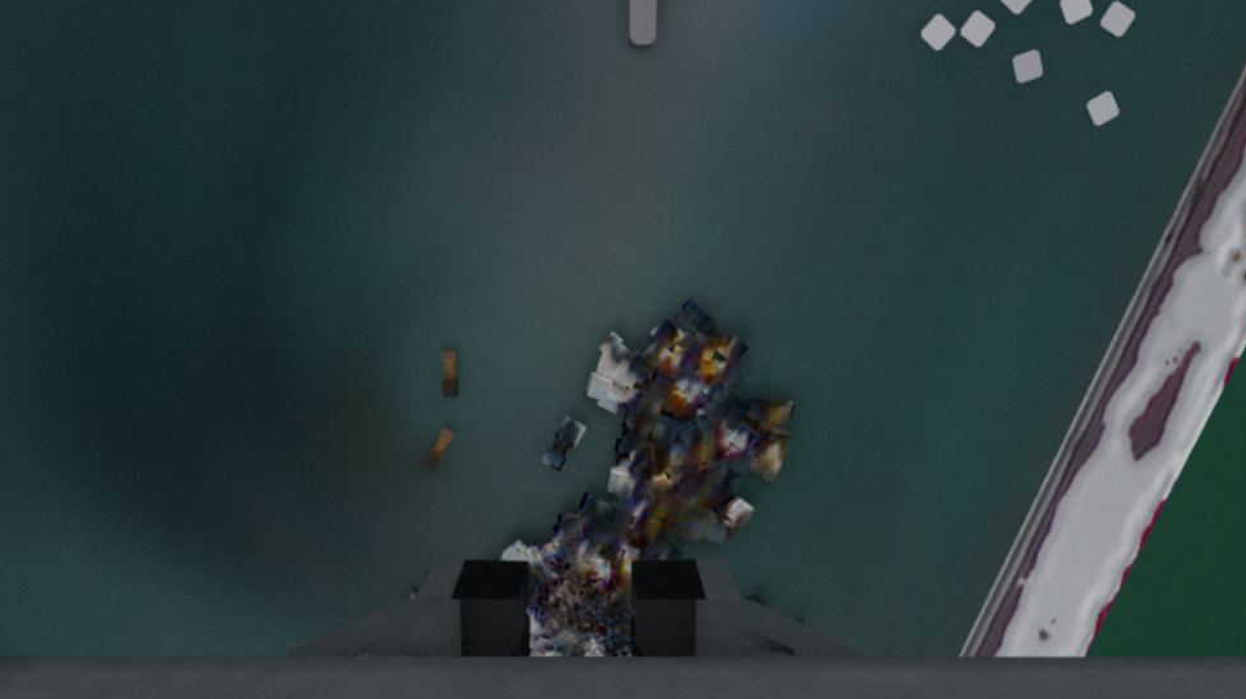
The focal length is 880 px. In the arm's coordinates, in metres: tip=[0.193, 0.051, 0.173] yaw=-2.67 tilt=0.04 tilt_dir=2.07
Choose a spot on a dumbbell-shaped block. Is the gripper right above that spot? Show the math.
Dumbbell-shaped block: pixel (554, 458)
Where the gripper would land: (588, 356)
Gap right in the image ≈ -0.013 m
Gap up in the image ≈ -0.039 m
Image right, in the arm's axes = (cos(yaw), sin(yaw)) = (cos(-2.67), sin(-2.67)) = (-0.891, -0.454)
Image up, in the arm's axes = (-sin(yaw), cos(yaw)) = (0.454, -0.891)
Move = gap right × image right + gap up × image up = -0.013 × (-0.891, -0.454) + (-0.039) × (0.454, -0.891) = (-0.006, 0.041) m
Goal = tip + move = (0.193, 0.051) + (-0.006, 0.041) = (0.187, 0.092) m
Length of the move = √((-0.006)² + 0.041²) = 0.041 m
Lined up (within 0.02 m)? 0.041 ≥ 0.02, so no
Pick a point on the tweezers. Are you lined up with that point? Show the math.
Tweezers: pixel (638, 13)
Where the gripper would land: (588, 356)
Gap right in the image ≈ 0.018 m
Gap up in the image ≈ 0.120 m
Image right, in the arm's axes = (cos(yaw), sin(yaw)) = (cos(-2.67), sin(-2.67)) = (-0.891, -0.454)
Image up, in the arm's axes = (-sin(yaw), cos(yaw)) = (0.454, -0.891)
Move = gap right × image right + gap up × image up = 0.018 × (-0.891, -0.454) + 0.120 × (0.454, -0.891) = (0.038, -0.115) m
Goal = tip + move = (0.193, 0.051) + (0.038, -0.115) = (0.231, -0.064) m
Length of the move = √(0.038² + (-0.115)²) = 0.121 m
Lined up (within 0.02 m)? 0.121 ≥ 0.02, so no
